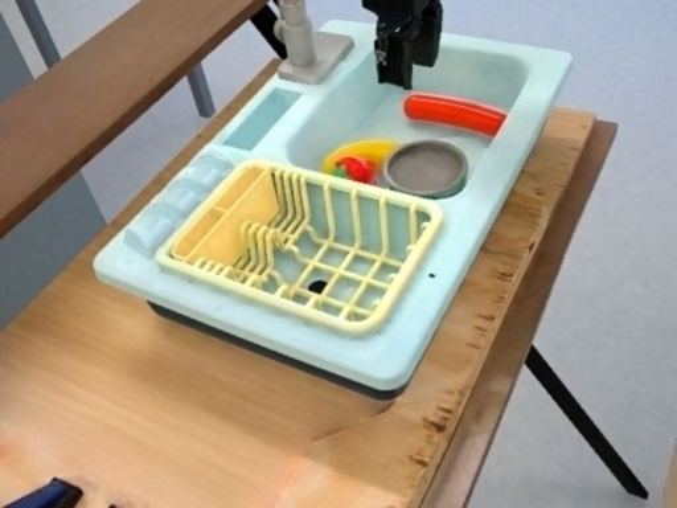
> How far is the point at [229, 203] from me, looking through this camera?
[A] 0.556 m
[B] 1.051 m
A
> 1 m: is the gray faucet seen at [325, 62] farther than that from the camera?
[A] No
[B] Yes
A
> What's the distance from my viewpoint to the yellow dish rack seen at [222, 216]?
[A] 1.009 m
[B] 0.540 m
B
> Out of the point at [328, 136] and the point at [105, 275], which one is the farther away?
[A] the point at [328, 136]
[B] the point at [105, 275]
A
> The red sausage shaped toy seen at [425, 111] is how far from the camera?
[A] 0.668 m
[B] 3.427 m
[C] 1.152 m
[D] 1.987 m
A
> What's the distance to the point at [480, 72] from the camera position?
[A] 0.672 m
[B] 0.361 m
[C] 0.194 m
A
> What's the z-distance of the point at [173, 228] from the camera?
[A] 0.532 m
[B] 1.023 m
A
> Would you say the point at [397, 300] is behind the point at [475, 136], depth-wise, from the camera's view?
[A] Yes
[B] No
B
